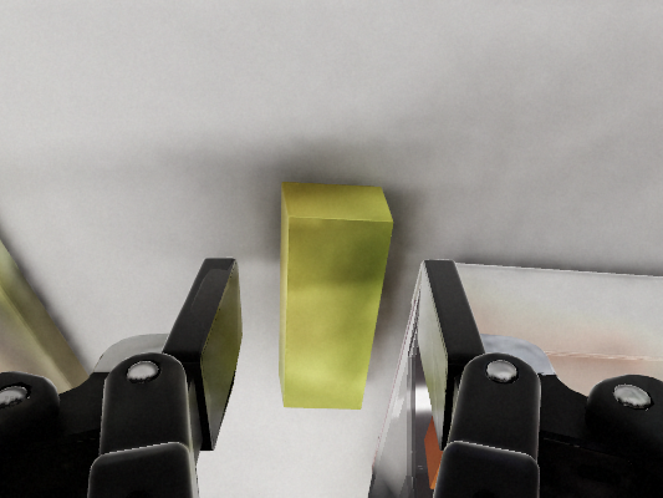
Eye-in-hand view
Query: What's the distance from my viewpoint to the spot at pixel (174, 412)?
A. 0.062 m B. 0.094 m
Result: B
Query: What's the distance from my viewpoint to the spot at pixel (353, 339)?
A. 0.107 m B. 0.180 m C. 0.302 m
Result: B
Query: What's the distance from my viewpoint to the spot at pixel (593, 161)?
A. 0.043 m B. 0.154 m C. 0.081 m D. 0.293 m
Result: B
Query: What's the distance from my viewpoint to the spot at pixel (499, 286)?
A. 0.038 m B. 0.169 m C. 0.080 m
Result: B
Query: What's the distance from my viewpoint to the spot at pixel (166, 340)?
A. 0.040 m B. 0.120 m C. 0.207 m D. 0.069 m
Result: B
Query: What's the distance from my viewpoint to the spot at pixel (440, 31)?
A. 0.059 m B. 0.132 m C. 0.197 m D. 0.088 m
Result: B
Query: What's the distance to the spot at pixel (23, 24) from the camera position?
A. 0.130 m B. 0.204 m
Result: A
